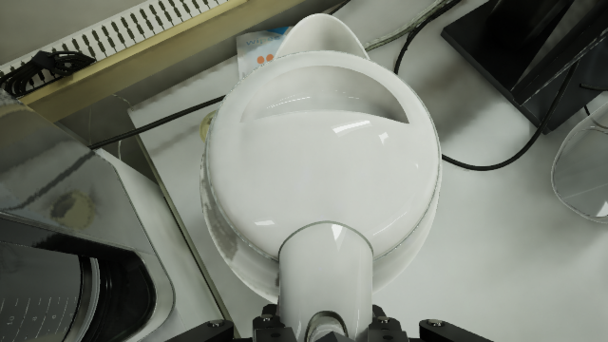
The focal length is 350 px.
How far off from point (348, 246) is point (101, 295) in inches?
10.58

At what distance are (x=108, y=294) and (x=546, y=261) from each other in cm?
53.9

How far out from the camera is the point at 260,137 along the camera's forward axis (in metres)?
0.14

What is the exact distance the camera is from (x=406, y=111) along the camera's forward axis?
15.1cm

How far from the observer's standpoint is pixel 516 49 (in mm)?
580

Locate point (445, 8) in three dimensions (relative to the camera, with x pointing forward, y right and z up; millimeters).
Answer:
(594, 238, 275)

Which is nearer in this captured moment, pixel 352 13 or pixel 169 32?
pixel 169 32

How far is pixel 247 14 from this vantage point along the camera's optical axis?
1.586 ft

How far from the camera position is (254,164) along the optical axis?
5.59 inches

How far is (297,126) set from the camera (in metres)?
0.14

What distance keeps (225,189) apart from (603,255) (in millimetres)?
579

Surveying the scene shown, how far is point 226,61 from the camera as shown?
59.4 centimetres

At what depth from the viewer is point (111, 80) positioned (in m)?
0.45

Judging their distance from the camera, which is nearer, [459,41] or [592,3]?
[592,3]

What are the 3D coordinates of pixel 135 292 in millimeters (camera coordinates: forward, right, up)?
(306, -147, -106)

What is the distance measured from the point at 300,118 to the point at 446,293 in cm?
43.0
